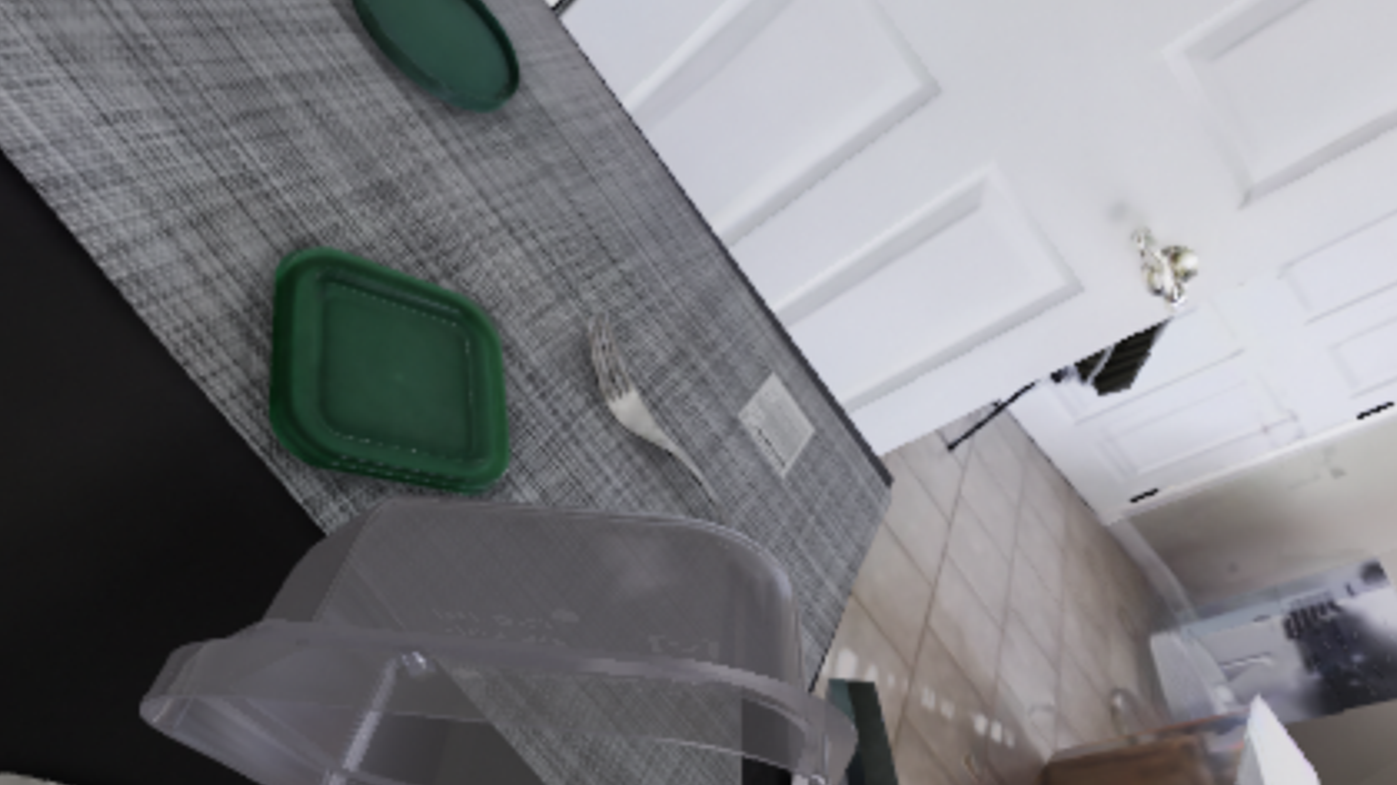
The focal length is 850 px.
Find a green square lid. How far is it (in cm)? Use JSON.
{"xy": [410, 370], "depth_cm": 31.8}
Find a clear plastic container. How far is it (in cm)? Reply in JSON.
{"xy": [414, 726], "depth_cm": 16.7}
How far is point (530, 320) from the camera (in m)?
0.38
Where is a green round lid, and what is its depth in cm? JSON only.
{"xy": [454, 48], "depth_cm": 41.9}
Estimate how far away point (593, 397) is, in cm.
39.2
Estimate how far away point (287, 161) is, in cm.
32.1
